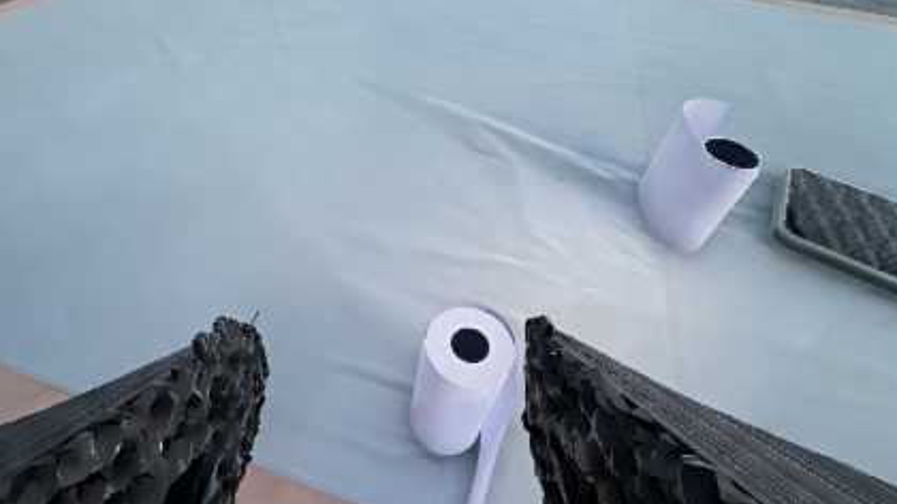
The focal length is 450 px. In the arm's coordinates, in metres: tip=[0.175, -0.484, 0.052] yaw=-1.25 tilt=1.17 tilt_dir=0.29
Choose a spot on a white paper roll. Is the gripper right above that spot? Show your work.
White paper roll: at (455, 402)
Where the gripper would land: (379, 494)
Error right in the picture ≈ 0.021 m
Error up in the picture ≈ 0.014 m
Picture right, in the arm's axes = (cos(yaw), sin(yaw)) = (cos(-1.25), sin(-1.25)) = (0.315, -0.949)
Picture up, in the arm's axes = (-sin(yaw), cos(yaw)) = (0.949, 0.315)
Move = error right × picture right + error up × picture up = 0.021 × (0.315, -0.949) + 0.014 × (0.949, 0.315) = (0.020, -0.016) m
New position = tip + move = (0.175, -0.484) + (0.020, -0.016) = (0.195, -0.500) m
Distance to move = √(0.020² + (-0.016)²) = 0.026 m
Lined up (within 0.02 m)? 0.026 ≥ 0.02, so no
